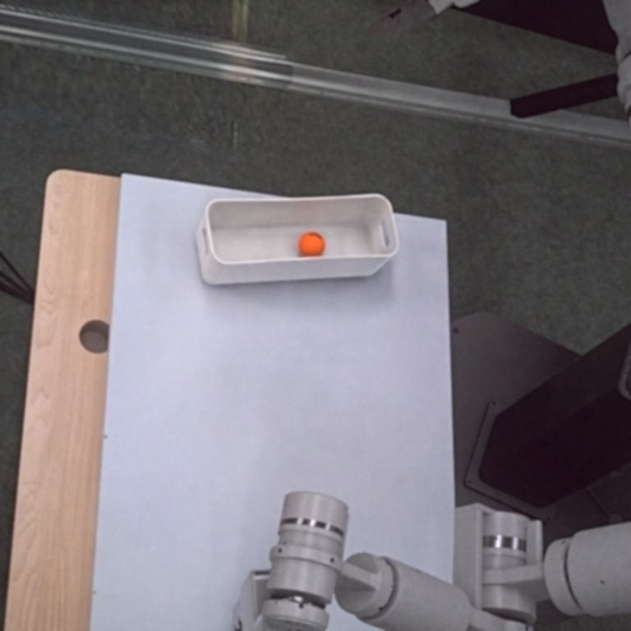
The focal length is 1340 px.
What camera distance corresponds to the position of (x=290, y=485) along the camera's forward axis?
1.848 m

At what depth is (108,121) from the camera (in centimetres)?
274.1

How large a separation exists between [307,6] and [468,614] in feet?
6.087

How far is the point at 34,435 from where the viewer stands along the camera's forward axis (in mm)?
1787

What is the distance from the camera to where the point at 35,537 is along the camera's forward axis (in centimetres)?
174.0

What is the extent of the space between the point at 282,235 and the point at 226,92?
95.3cm

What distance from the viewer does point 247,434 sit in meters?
1.857

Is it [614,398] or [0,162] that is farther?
[0,162]

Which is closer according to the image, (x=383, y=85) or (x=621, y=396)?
(x=621, y=396)

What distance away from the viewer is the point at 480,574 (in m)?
1.515

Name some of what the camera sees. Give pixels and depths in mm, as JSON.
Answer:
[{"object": "white rectangular tray", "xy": [265, 231], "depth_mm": 1968}]

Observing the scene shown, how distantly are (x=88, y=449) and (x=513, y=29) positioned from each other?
1.763m

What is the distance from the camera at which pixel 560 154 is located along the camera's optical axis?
305.4 centimetres

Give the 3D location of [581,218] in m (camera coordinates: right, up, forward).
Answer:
(0.595, 0.216, 3.006)

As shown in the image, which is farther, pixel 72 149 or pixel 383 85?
pixel 383 85

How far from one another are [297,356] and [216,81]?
43.28 inches

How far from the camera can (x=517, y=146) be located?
3.025 metres

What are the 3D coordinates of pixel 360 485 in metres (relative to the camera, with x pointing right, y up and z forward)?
(0.063, -0.238, 1.879)
